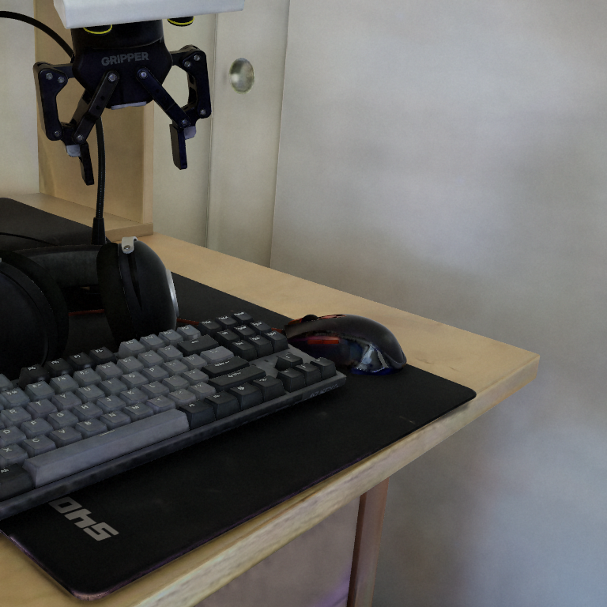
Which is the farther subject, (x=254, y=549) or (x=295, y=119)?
(x=295, y=119)

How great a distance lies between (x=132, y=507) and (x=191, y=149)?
1141mm

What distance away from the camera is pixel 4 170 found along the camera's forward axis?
1262 mm

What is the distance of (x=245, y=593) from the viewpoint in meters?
0.800

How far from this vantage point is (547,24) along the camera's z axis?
3.547 ft

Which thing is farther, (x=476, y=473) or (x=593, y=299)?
(x=476, y=473)

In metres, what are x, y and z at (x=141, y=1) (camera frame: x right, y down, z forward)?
(-0.114, -0.211, 0.569)

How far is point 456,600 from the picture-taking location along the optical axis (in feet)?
4.493

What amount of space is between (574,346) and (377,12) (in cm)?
57.9

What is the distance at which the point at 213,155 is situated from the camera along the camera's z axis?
5.239ft

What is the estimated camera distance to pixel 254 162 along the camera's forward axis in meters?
1.532

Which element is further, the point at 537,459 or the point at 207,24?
the point at 207,24

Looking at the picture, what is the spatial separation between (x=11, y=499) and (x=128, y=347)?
19.4 centimetres

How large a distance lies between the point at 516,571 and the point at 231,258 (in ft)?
2.241

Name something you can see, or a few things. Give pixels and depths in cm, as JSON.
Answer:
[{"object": "black computer mouse", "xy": [334, 338], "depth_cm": 73.5}, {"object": "black gooseneck microphone", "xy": [98, 239], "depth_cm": 85.3}]

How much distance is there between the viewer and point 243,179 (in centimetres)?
156.0

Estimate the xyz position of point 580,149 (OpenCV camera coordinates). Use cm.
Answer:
(37.0, -20.5, 108.7)

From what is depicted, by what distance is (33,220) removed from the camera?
1.080 m
